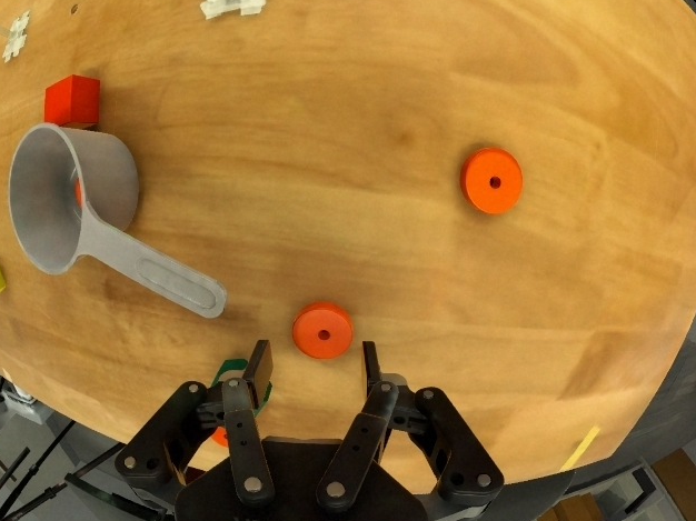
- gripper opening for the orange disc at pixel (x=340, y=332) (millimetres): 36
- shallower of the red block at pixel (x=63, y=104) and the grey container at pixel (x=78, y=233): red block
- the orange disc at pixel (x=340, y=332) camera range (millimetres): 183
